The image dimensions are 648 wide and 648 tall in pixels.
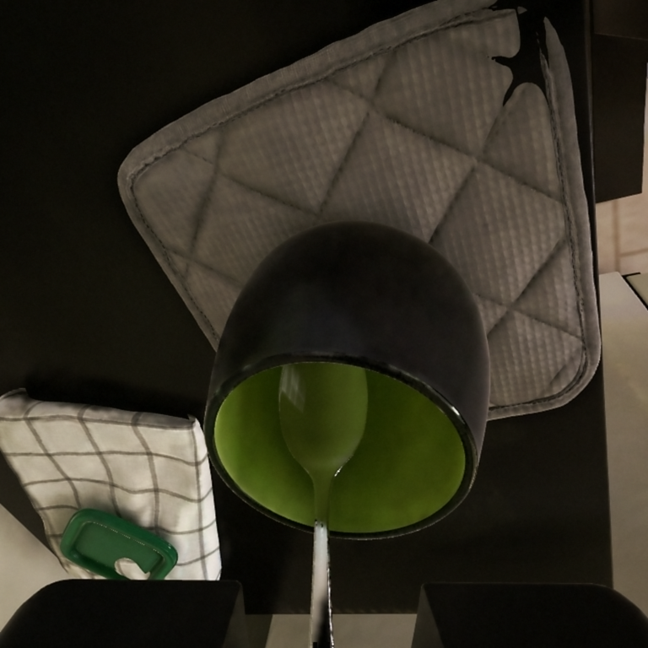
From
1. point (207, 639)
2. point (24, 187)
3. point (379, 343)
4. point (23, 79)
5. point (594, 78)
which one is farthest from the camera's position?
point (594, 78)

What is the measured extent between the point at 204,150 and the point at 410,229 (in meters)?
0.100

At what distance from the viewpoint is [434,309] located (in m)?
0.145

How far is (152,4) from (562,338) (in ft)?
0.789

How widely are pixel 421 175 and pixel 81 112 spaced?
16.0 centimetres

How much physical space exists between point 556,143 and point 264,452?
175mm

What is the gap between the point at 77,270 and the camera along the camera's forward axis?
0.885ft

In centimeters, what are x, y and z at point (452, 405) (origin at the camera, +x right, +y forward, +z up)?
(3.6, 12.9, -2.3)

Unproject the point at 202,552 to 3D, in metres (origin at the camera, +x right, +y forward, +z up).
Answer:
(-0.102, 0.391, -0.191)

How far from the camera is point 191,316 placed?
0.275 m

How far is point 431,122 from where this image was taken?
194mm

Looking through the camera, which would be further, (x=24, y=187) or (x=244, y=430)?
(x=24, y=187)

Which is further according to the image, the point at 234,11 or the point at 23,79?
the point at 23,79

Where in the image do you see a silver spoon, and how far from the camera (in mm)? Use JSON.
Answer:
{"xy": [332, 391], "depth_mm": 189}

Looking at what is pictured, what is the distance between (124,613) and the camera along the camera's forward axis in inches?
1.60

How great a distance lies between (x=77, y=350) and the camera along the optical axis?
12.05 inches

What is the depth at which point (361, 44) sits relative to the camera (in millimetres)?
180

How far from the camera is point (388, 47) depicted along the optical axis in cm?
18.1
